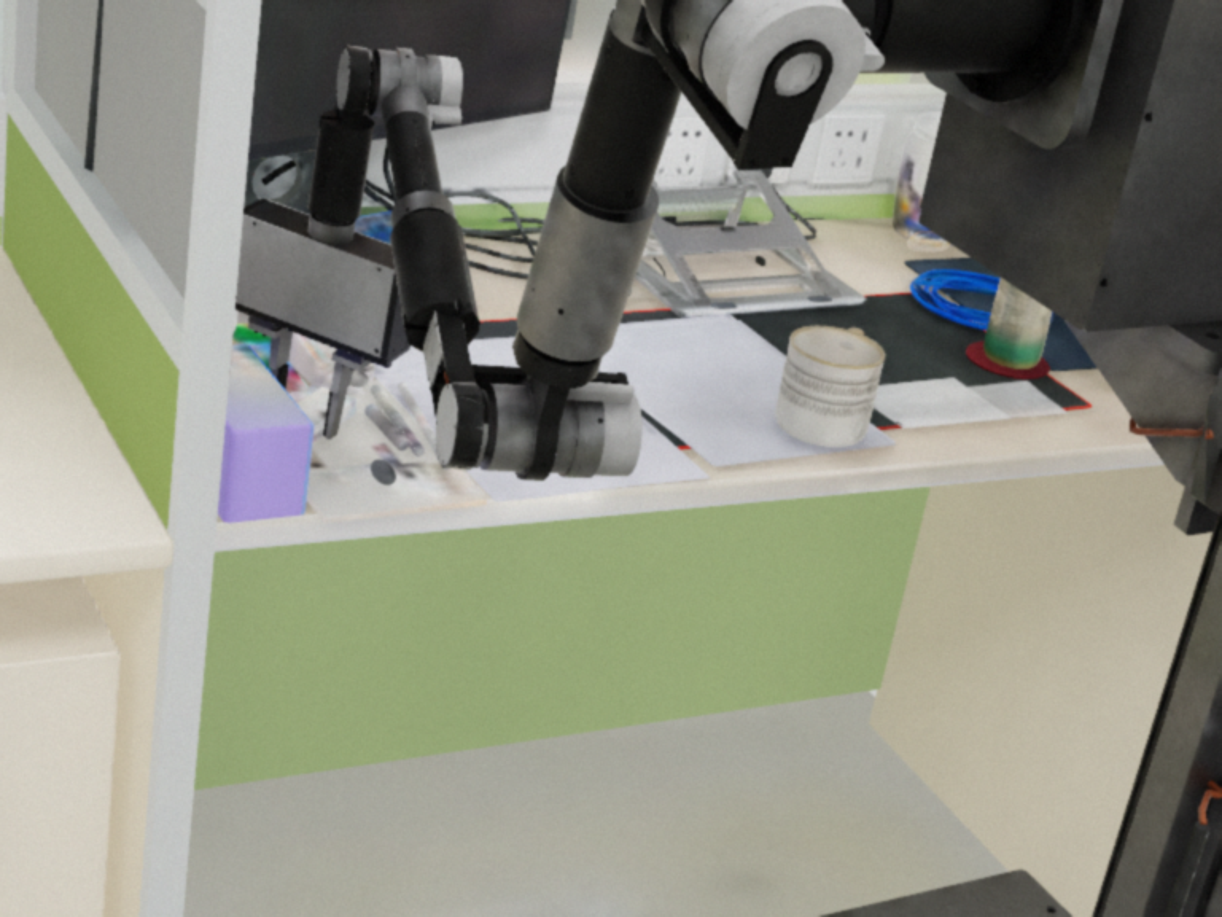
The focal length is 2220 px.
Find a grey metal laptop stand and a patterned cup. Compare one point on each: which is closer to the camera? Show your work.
Grey metal laptop stand: at (702, 239), depth ≈ 230.9 cm
Patterned cup: at (828, 405), depth ≈ 196.6 cm
Comparison: 196.6 < 230.9
Answer: patterned cup
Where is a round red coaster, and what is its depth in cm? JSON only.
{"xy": [1041, 370], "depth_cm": 223.1}
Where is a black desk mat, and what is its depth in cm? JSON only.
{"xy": [904, 341], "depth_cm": 224.9}
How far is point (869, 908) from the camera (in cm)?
201.3
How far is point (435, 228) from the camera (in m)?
1.59
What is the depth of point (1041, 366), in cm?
223.9
